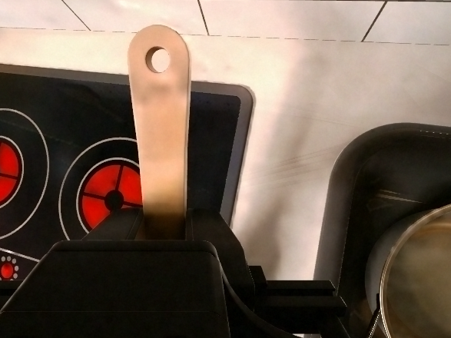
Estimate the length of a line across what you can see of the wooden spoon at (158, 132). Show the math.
Actual size: about 1.7 cm
Edge pixels: (136, 132), (188, 132)
Apparent size = 188 - 136 = 52 px
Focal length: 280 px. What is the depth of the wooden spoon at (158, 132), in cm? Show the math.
Depth = focal length * actual size / apparent size = 280 * 1.7 / 52 = 9.2 cm
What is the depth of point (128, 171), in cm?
19.6
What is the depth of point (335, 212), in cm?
15.9
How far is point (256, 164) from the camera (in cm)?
17.9
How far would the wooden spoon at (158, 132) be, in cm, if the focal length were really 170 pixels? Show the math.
Depth = focal length * actual size / apparent size = 170 * 1.7 / 52 = 5.6 cm
